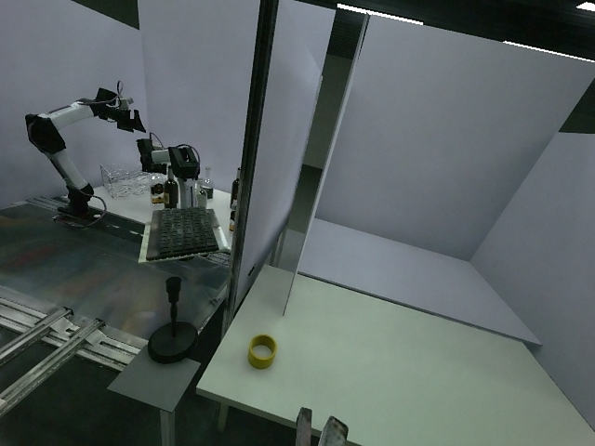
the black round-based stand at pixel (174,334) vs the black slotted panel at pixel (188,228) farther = The black round-based stand
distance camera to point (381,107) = 142 cm
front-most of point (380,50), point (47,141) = Point (47,141)
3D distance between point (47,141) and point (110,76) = 76 cm
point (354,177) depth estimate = 161 cm
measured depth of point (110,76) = 140 cm
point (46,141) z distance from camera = 92 cm
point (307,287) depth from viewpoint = 106 cm
